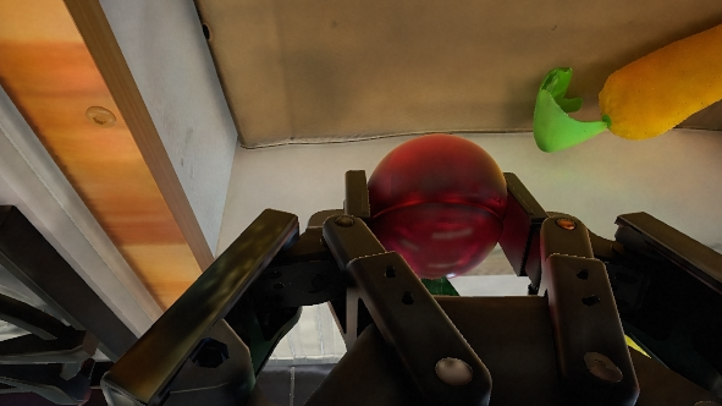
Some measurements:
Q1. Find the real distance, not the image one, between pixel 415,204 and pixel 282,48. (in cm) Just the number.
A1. 11.8

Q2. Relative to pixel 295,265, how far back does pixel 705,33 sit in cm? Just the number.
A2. 9.1

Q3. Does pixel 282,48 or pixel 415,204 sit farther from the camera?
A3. pixel 282,48

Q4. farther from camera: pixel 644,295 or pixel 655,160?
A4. pixel 655,160

